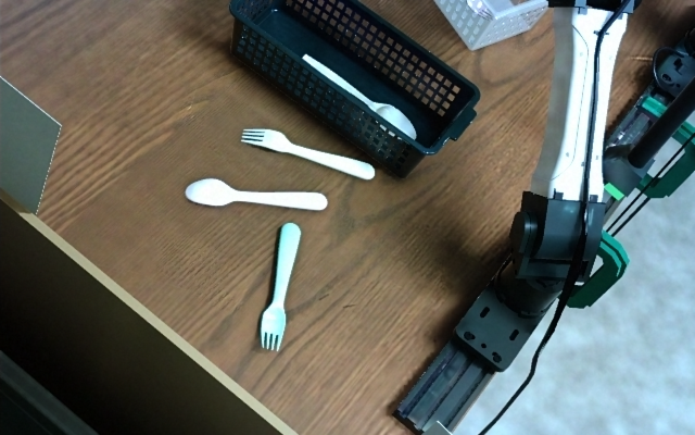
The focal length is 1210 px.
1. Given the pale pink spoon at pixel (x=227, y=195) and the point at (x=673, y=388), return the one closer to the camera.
pale pink spoon at pixel (x=227, y=195)
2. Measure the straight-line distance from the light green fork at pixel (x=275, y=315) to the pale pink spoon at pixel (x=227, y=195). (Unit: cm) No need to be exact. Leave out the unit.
15
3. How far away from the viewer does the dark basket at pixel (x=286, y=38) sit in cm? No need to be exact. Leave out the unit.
147
